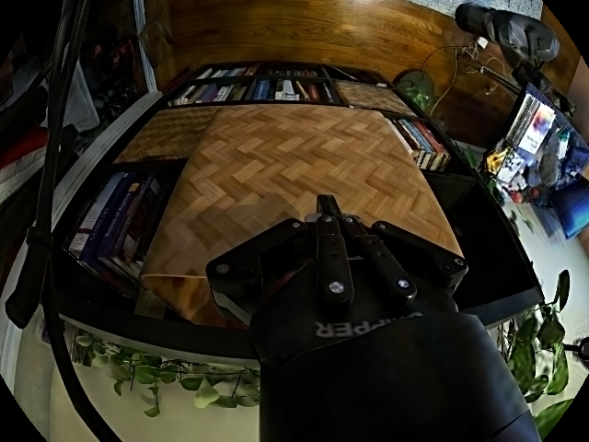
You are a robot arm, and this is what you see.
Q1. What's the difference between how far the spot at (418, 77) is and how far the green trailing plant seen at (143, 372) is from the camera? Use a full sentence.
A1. Along the viewing axis, the spot at (418, 77) lies beyond the green trailing plant seen at (143, 372) by 76.9 centimeters.

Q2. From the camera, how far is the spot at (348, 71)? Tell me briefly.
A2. The spot at (348, 71) sits 117.1 centimeters from the camera.

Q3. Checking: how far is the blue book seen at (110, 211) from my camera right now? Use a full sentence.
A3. Measured from the camera, the blue book seen at (110, 211) is 38.0 centimeters away.

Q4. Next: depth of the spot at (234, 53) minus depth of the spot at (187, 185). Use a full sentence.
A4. The camera's distance to the spot at (234, 53) is greater than its distance to the spot at (187, 185) by 87.1 centimeters.

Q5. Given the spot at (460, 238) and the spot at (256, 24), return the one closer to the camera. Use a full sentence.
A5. Of the spot at (256, 24) and the spot at (460, 238), the one nearer the lens is the spot at (460, 238).

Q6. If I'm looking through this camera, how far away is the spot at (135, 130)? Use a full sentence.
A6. The spot at (135, 130) has a depth from the camera of 58.1 centimeters.

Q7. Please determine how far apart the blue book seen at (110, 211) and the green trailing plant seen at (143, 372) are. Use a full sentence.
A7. Between the blue book seen at (110, 211) and the green trailing plant seen at (143, 372), the distance is 39.5 centimeters.

